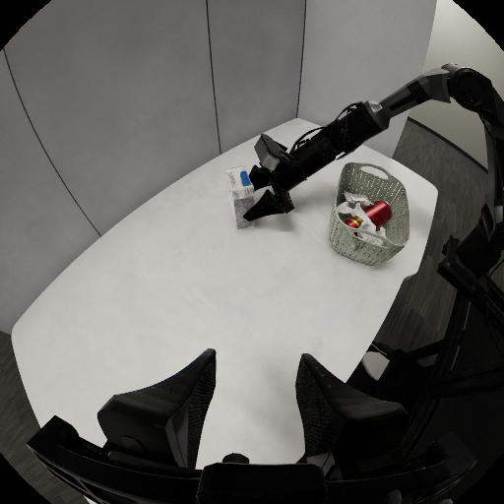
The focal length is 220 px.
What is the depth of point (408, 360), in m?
0.647
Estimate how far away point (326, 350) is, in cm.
31.3
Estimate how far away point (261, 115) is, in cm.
62.4
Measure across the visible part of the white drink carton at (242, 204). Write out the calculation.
Actual span ~ 12.1 cm
Edge pixels: (238, 167), (246, 228)
Span in the image = sqrt((246 - 238)**2 + (228 - 167)**2) = 62 px
